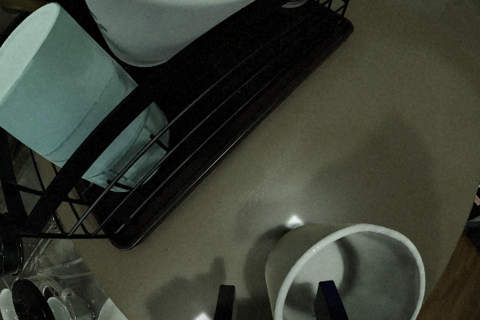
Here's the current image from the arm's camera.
| left-right and up-down from the gripper axis to the black dish rack seen at (215,70) (inches) | 2.1 left and 4.9 up |
| point (181,201) left/right of gripper | left |
| point (369,146) lateral position vs fingertips (inches) | 3.9 right |
